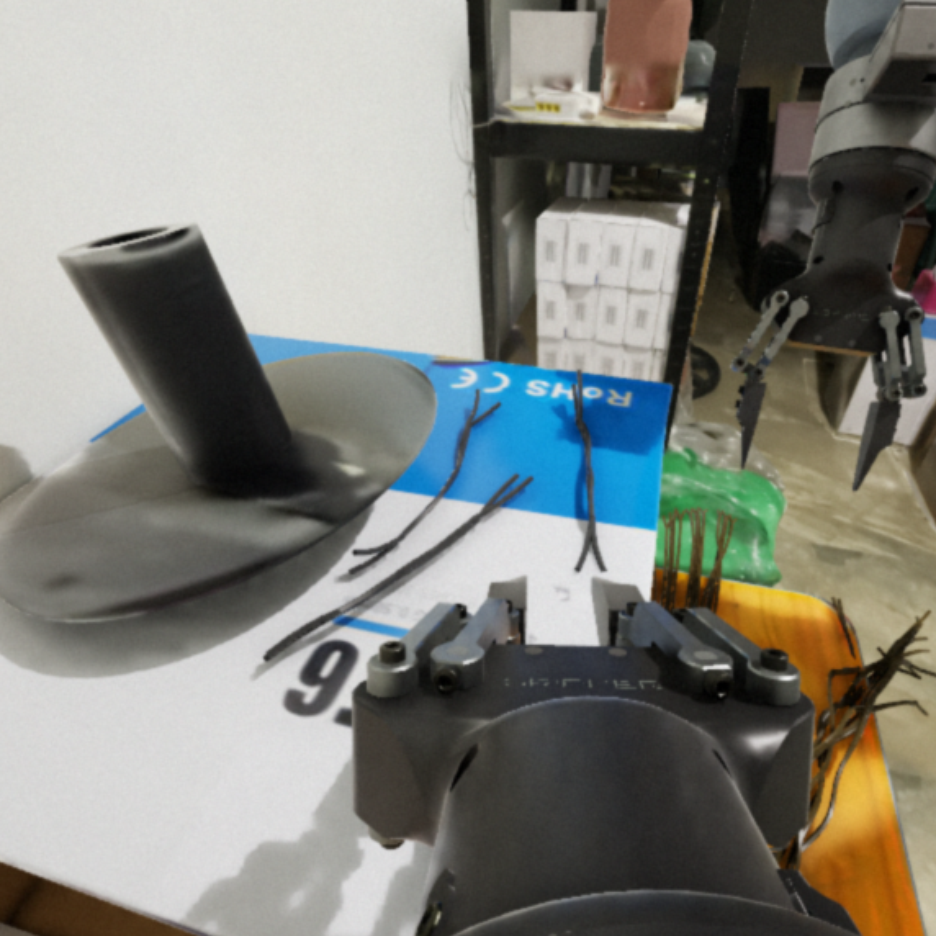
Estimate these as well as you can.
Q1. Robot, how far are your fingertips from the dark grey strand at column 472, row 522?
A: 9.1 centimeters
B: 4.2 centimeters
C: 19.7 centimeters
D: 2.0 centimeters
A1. A: 9.1 centimeters

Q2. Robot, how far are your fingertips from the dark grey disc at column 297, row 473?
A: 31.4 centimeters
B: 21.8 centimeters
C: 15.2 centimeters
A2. C: 15.2 centimeters

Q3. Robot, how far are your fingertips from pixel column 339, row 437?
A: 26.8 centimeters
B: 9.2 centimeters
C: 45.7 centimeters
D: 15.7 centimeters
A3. D: 15.7 centimeters

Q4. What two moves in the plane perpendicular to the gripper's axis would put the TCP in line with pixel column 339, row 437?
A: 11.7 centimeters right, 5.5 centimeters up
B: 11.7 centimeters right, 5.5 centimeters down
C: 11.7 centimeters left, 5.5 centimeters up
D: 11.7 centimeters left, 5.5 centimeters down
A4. C: 11.7 centimeters left, 5.5 centimeters up

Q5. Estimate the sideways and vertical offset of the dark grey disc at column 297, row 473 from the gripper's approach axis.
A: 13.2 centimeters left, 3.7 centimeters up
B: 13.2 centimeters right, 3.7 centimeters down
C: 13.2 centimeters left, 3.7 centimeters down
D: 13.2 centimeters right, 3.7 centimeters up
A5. A: 13.2 centimeters left, 3.7 centimeters up

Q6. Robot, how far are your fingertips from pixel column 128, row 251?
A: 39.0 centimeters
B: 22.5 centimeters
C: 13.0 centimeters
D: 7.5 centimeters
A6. B: 22.5 centimeters

